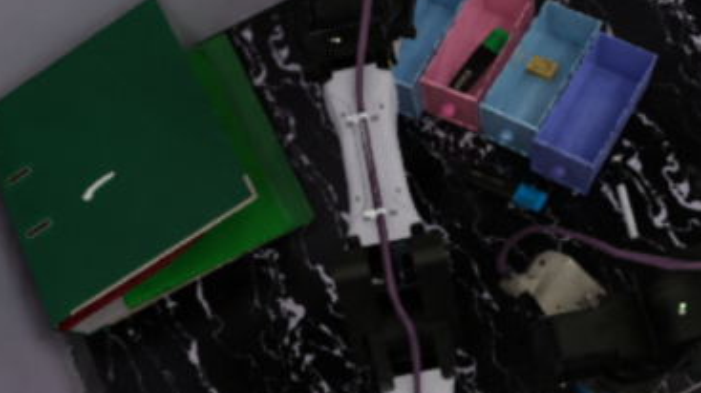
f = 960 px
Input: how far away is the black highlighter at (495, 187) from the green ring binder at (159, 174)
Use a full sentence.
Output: The straight-line distance between the green ring binder at (159, 174) and the black highlighter at (495, 187) is 39.6 centimetres.
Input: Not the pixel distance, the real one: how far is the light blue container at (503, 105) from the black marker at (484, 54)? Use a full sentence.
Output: The distance from the light blue container at (503, 105) to the black marker at (484, 54) is 7.1 centimetres.
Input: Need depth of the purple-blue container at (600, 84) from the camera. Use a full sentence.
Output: From the lens, the purple-blue container at (600, 84) is about 119.4 centimetres away.
